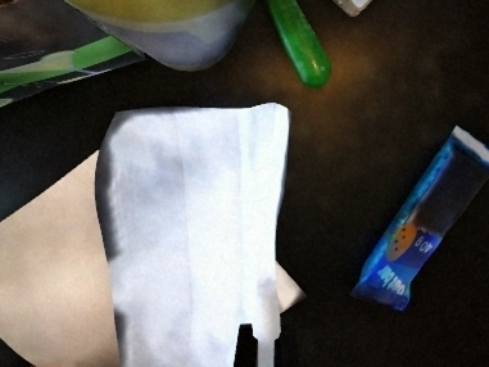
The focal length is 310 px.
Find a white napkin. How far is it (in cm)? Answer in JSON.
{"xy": [172, 163], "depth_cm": 18.0}
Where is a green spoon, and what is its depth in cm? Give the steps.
Position in the image: (289, 13)
Edge pixels: (278, 35), (307, 20)
Size in pixels = √((307 − 278)² + (35 − 20)²) = 33 px
True size ≈ 2.0 cm
Distance = focal length × true size ÷ size in pixels = 310 × 2.0 ÷ 33 = 18.8 cm
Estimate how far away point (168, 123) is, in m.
0.17
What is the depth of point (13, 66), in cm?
10.7
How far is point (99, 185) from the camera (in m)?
0.16
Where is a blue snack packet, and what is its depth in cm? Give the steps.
Position in the image: (412, 220)
Edge pixels: (372, 302), (480, 142)
Size in pixels = √((480 − 372)² + (302 − 142)²) = 193 px
True size ≈ 14.2 cm
Distance = focal length × true size ÷ size in pixels = 310 × 14.2 ÷ 193 = 22.8 cm
